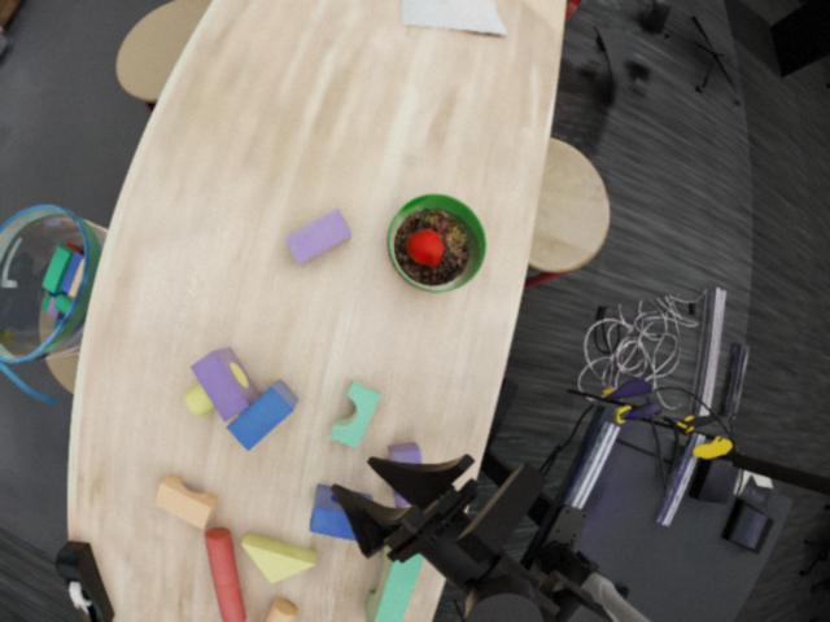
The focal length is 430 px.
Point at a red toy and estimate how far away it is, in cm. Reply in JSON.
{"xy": [422, 253], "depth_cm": 49.9}
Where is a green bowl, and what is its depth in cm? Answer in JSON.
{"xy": [413, 206], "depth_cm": 51.4}
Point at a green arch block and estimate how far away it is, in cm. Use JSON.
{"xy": [363, 404], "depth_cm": 50.8}
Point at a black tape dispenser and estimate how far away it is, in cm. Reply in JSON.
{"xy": [73, 555], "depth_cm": 41.7}
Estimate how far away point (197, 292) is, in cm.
51.3
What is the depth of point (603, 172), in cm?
175.2
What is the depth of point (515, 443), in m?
1.62
